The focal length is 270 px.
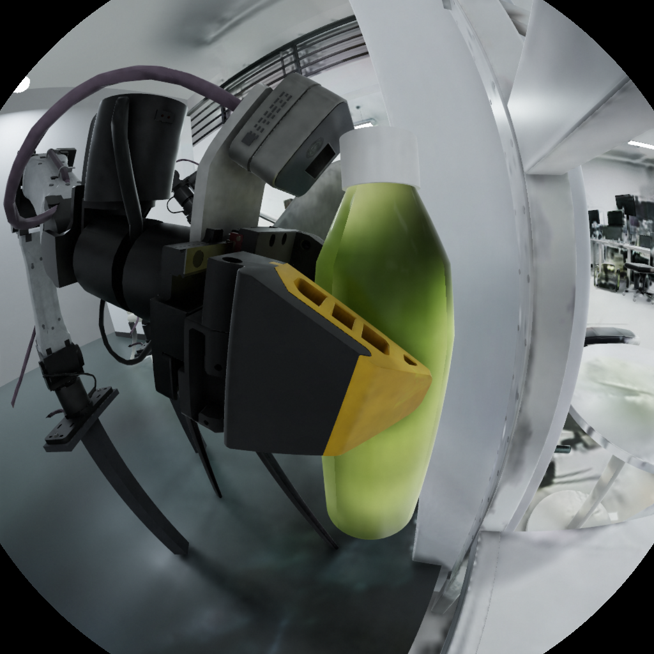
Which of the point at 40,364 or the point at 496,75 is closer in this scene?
the point at 496,75

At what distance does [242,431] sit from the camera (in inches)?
2.99

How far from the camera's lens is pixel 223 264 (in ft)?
0.21

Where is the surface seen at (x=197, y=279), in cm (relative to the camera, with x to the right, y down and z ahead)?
(-5.0, -1.8, 9.4)

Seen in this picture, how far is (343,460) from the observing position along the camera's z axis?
0.12 meters

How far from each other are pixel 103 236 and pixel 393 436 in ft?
0.58

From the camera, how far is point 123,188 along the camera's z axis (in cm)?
9.0

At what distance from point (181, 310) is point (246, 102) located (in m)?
0.08

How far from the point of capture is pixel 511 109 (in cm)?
10.3

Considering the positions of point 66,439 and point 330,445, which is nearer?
point 330,445

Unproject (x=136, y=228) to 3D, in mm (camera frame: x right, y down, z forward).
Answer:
(-97, -50, 108)

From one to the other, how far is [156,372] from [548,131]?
194mm

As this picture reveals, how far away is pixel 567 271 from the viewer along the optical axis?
0.424 ft

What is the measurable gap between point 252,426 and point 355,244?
66 millimetres

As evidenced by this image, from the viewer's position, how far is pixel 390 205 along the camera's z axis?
85 mm

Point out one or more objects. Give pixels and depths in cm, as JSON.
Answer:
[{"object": "black office chair", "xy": [610, 335], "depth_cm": 47.6}]

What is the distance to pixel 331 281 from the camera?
0.09 meters
